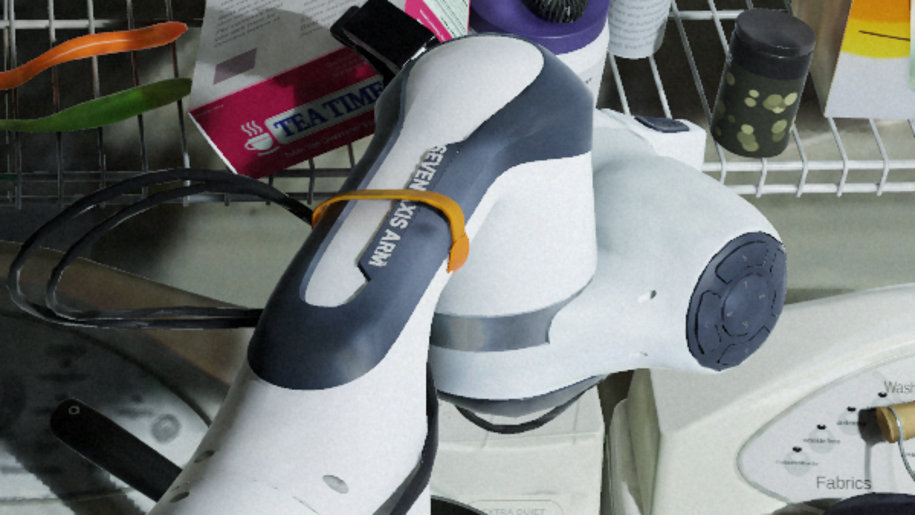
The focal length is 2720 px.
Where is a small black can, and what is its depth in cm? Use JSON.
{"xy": [746, 106], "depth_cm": 162.8}
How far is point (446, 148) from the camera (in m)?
1.197
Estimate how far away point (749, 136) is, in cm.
164.1
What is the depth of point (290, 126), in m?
1.586
